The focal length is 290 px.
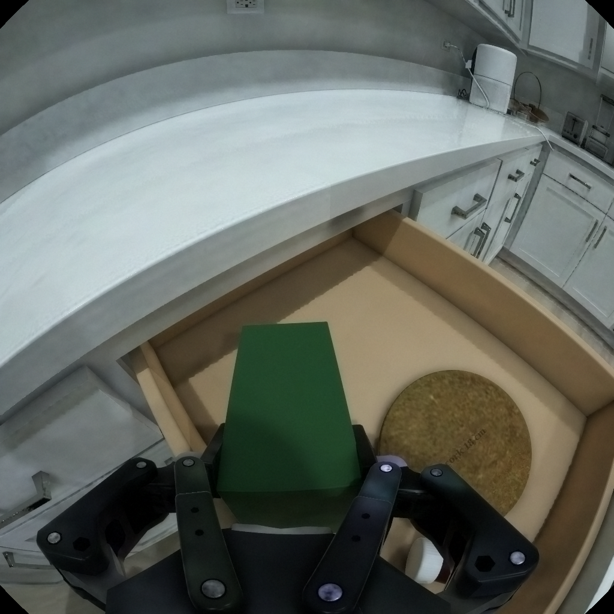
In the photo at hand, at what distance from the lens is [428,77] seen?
1037mm

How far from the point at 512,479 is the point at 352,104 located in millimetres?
770

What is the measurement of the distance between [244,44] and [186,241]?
0.795 metres

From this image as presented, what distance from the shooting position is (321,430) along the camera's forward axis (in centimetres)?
12.2

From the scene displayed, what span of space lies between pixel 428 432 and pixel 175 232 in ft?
0.969

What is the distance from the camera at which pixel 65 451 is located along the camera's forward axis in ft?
0.648

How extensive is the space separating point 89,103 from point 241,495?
0.791m

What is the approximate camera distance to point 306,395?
0.141m

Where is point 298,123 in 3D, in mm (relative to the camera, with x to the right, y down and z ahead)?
(-13, -294, 394)

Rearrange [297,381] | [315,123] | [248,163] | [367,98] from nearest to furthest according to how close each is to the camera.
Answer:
[297,381] < [248,163] < [315,123] < [367,98]

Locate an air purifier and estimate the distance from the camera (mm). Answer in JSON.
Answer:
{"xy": [484, 84], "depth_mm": 913}

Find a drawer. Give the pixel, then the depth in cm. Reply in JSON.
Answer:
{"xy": [78, 420], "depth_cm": 19.5}

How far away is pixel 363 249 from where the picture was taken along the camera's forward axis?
472mm

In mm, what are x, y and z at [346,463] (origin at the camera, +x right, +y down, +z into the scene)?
(17, 65, 106)

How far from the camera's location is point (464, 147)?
1.158 ft

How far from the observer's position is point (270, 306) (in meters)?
0.390

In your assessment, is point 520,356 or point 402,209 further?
point 402,209

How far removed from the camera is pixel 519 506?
0.641 feet

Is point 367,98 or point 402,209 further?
point 367,98
